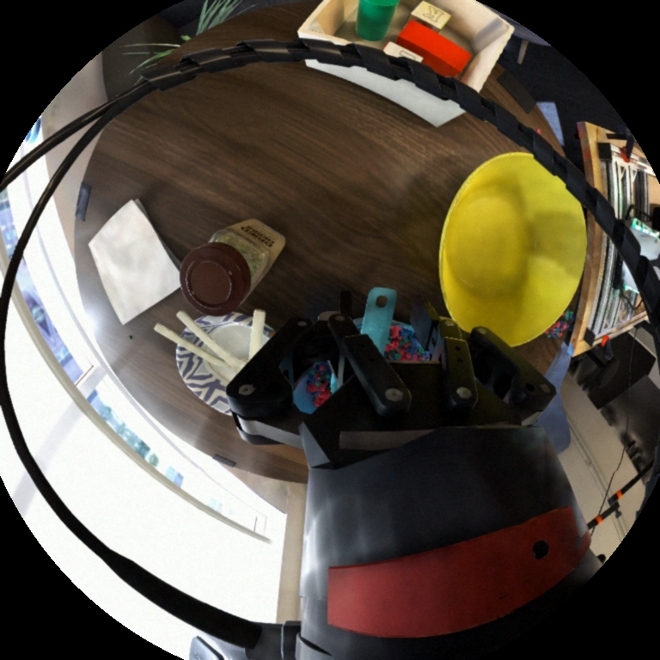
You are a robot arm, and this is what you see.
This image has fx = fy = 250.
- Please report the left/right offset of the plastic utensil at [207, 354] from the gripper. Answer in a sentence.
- The side-to-side move that centers the gripper on the plastic utensil at [207, 354] is 16.9 centimeters to the left.
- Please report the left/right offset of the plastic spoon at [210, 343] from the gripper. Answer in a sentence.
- The side-to-side move that centers the gripper on the plastic spoon at [210, 343] is 15.9 centimeters to the left.
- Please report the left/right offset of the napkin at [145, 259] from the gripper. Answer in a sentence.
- The side-to-side move that centers the gripper on the napkin at [145, 259] is 24.3 centimeters to the left.
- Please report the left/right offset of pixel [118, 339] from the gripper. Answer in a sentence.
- The side-to-side move that centers the gripper on pixel [118, 339] is 36.6 centimeters to the left.
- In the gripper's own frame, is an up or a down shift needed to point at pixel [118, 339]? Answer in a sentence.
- In the end effector's frame, the vertical direction toward pixel [118, 339] is down.
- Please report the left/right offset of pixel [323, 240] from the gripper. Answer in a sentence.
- The side-to-side move that centers the gripper on pixel [323, 240] is 4.3 centimeters to the left.
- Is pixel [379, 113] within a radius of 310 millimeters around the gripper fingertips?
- yes
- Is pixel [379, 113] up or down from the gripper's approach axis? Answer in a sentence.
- For pointing at pixel [379, 113], the required vertical shift in the end effector's frame is up.
